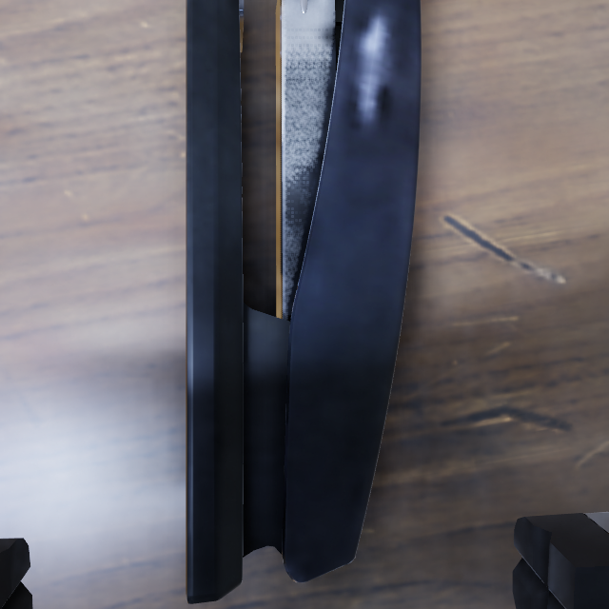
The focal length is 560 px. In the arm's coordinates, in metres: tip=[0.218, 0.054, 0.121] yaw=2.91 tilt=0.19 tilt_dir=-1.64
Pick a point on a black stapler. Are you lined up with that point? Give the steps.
Black stapler: pixel (256, 473)
Where the gripper would land: (280, 507)
Error right in the image ≈ -0.005 m
Error up in the image ≈ 0.008 m
Image right, in the arm's axes = (cos(yaw), sin(yaw)) = (cos(2.91), sin(2.91)) = (-0.973, 0.230)
Image up, in the arm's axes = (-sin(yaw), cos(yaw)) = (-0.230, -0.973)
Move = error right · image right + error up · image up = -0.005 · (-0.973, 0.230) + 0.008 · (-0.230, -0.973) = (0.003, -0.009) m
New position = tip + move = (0.218, 0.054) + (0.003, -0.009) = (0.221, 0.045) m
Length of the move = √(0.003² + (-0.009)²) = 0.009 m
Lined up (within 0.02 m)? 0.009 < 0.02, so yes
